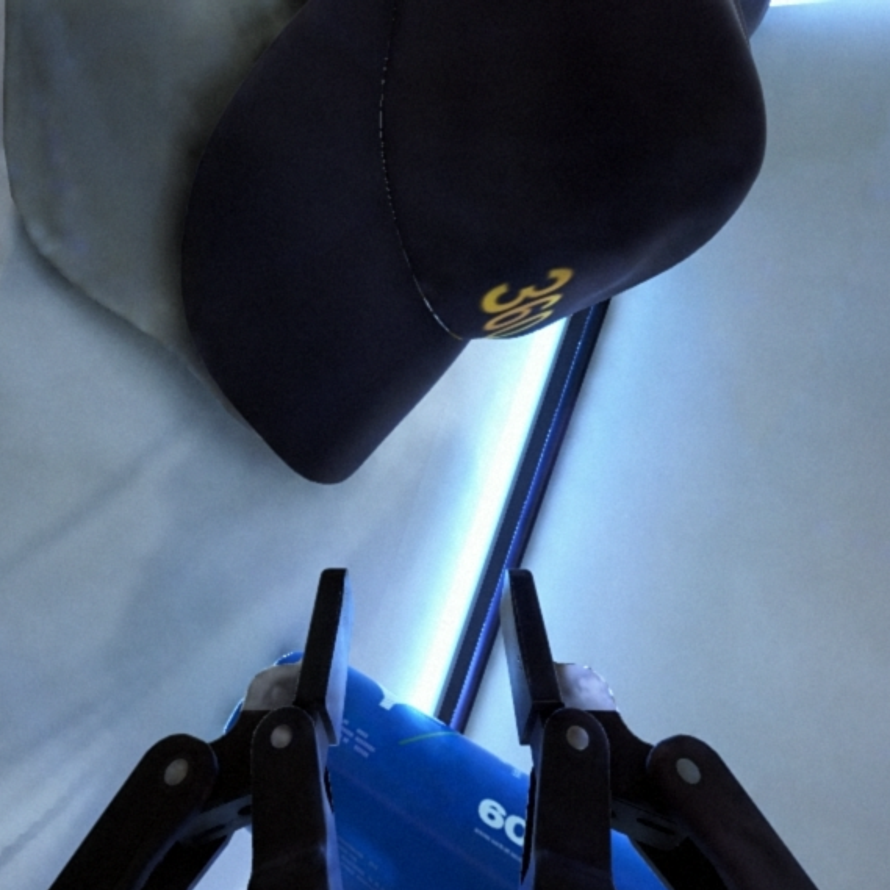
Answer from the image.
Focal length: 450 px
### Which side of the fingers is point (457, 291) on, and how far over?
right: 0.4 in

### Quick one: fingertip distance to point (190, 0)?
5.6 in

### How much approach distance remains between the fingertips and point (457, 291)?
2.2 in

